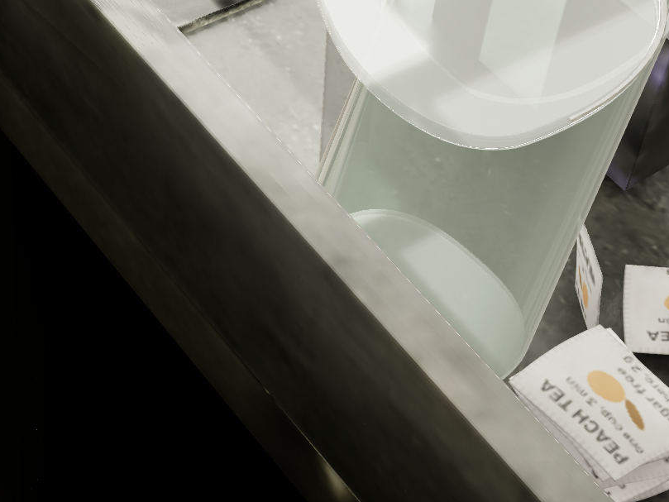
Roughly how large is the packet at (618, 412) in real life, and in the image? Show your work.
Real size ≈ 5.7 cm
Edges: (550, 349), (662, 453)
Size in the image = √((662 - 550)² + (453 - 349)²) = 153 px
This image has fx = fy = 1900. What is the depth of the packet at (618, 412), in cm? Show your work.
Distance = focal length · real size / size in the image = 1900 · 5.7 / 153 = 70.8 cm
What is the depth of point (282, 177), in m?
0.672
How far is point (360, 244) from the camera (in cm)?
65.7
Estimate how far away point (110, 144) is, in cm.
75.8
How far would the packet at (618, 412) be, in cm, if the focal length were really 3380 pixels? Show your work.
Distance = focal length · real size / size in the image = 3380 · 5.7 / 153 = 125.9 cm
